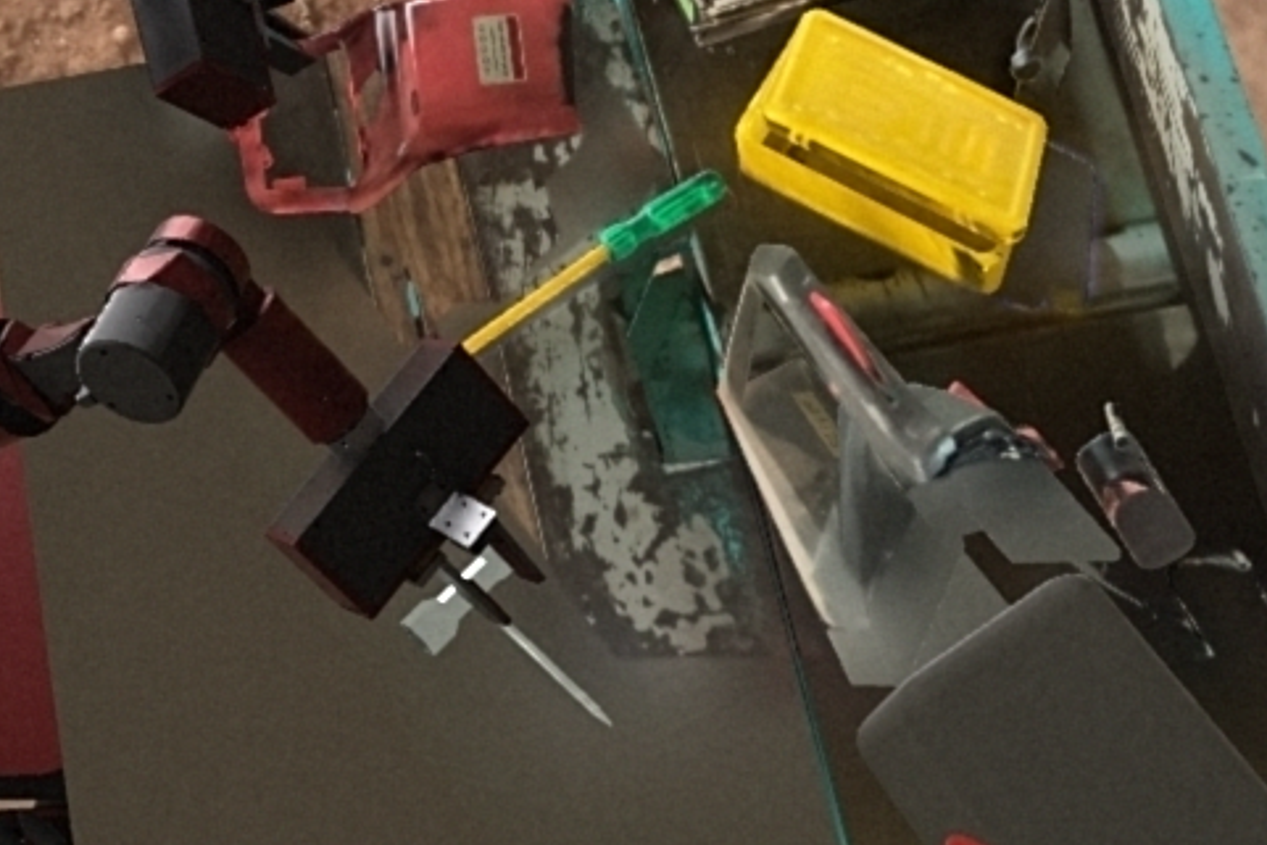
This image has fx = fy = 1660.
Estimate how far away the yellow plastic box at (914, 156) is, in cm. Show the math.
Real size ≈ 20.2 cm
Edge pixels: (764, 81), (1026, 213)
Size in the image = sqrt((1026 - 764)^2 + (213 - 81)^2) = 293 px
Distance = focal length * real size / size in the image = 1660 * 20.2 / 293 = 114.4 cm
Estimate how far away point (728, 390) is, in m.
1.137
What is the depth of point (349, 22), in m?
1.143
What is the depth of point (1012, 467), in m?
1.009
